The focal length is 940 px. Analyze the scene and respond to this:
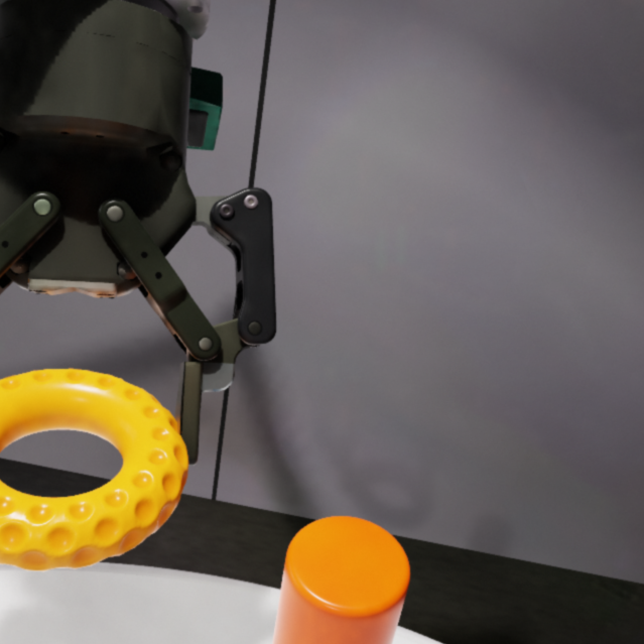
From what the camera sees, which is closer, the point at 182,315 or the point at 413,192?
the point at 182,315

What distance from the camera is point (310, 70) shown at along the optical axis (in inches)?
58.61

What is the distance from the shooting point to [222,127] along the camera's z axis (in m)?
1.564

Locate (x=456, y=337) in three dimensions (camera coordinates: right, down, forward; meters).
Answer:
(0.246, 0.027, 1.731)

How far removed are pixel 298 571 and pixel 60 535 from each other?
7.6 cm

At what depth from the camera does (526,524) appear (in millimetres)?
1960

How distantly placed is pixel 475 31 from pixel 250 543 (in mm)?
1109

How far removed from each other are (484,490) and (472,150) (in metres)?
0.742

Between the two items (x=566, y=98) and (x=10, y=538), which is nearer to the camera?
(x=10, y=538)

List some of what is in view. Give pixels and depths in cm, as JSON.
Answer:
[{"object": "yellow orange ring", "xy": [80, 536], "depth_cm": 30.3}]

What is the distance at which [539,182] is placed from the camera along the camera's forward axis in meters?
1.542

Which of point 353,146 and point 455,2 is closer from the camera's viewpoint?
point 455,2

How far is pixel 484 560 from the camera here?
2.001 metres

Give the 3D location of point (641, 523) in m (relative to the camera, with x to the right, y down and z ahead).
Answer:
(0.647, 0.407, 1.918)

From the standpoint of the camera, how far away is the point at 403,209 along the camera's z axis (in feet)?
5.255

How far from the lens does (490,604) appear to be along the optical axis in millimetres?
1911

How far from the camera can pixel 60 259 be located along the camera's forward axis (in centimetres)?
34.4

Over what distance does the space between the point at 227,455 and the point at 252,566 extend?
0.745 feet
